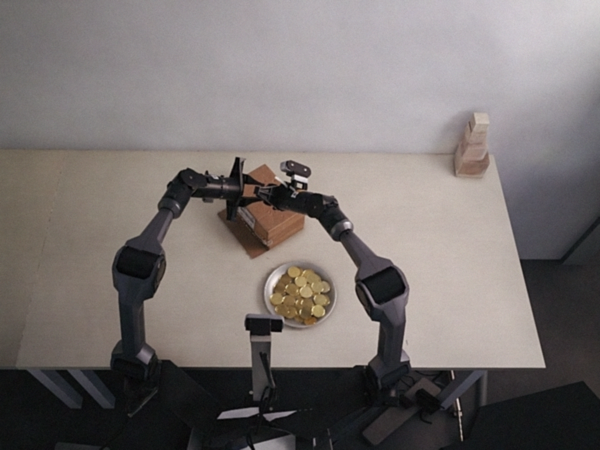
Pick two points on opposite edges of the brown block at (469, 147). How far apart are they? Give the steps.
Actual size ≈ 9.0 cm
Opposite edges: (458, 145), (486, 152)
Size in the image = √((486 − 458)² + (152 − 145)²) = 29 px
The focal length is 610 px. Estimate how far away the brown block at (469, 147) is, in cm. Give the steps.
Distance = focal length × actual size ÷ size in the image = 610 × 9.0 ÷ 29 = 189.3 cm
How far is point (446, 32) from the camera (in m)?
1.54
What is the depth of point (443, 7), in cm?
147.1
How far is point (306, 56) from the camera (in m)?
1.60
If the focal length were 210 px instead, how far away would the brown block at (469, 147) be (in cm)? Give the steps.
Distance = focal length × actual size ÷ size in the image = 210 × 9.0 ÷ 29 = 65.2 cm
